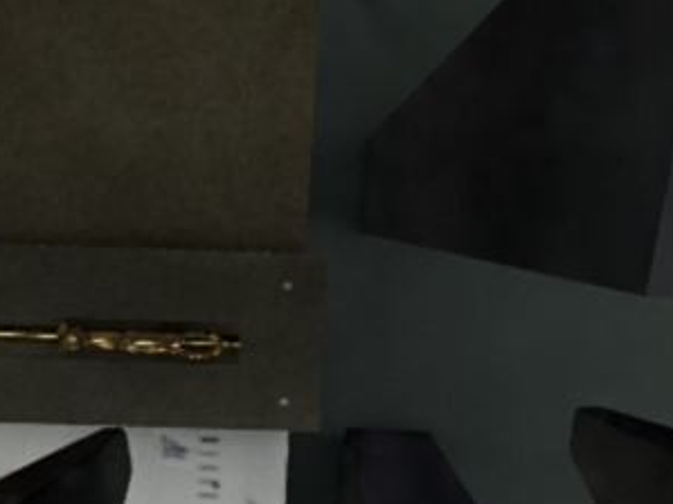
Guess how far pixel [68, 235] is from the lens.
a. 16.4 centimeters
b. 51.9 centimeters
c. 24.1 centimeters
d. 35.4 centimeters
a. 16.4 centimeters
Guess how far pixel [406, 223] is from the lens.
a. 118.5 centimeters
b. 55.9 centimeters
b. 55.9 centimeters
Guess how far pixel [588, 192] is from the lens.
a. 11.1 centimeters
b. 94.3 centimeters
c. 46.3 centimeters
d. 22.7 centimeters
d. 22.7 centimeters
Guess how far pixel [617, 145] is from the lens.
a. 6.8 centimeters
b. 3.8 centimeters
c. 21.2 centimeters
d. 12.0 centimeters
c. 21.2 centimeters
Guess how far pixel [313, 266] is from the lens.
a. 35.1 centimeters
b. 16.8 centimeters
b. 16.8 centimeters
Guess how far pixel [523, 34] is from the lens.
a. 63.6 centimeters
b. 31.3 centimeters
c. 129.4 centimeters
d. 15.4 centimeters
b. 31.3 centimeters
